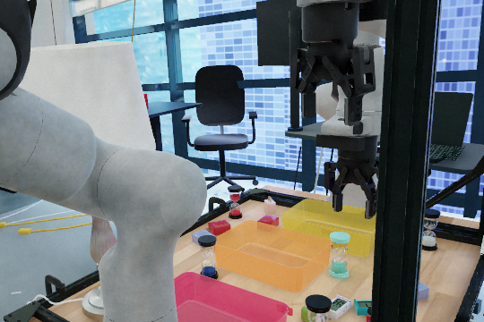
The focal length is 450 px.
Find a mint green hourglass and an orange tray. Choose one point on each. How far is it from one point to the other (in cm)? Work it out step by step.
Mint green hourglass: at (341, 249), depth ≈ 104.9 cm
Orange tray: at (295, 255), depth ≈ 118.2 cm
Gap in the image plane ≈ 9.0 cm
Depth gap = 118.2 - 104.9 = 13.3 cm
Straight-line distance = sqrt(gap in the image plane^2 + depth gap^2) = sqrt(9.0^2 + 13.3^2) = 16.1 cm
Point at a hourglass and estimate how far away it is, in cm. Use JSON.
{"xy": [208, 241], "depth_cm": 106.5}
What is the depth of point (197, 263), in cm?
117.5
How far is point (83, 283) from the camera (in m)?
1.073
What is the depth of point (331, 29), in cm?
58.8
